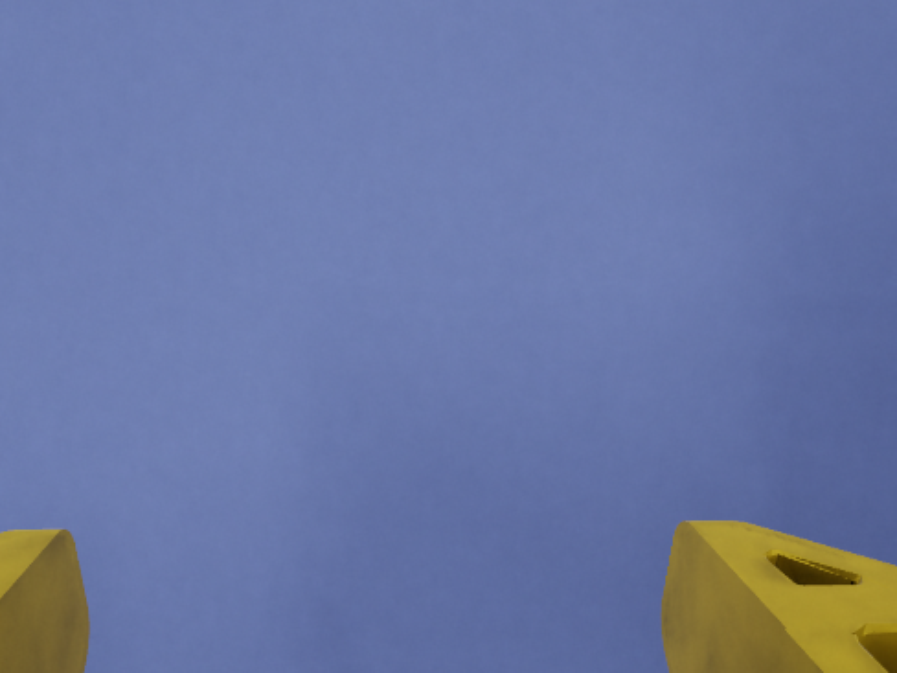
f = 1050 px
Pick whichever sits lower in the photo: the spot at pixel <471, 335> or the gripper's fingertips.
the gripper's fingertips
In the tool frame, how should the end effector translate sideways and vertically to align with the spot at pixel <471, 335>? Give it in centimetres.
right: 1.5 / down: 2.0
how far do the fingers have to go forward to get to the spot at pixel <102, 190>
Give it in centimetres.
8.0
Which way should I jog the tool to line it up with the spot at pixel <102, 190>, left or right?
left
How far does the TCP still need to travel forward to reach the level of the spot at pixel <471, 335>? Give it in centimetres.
6.9
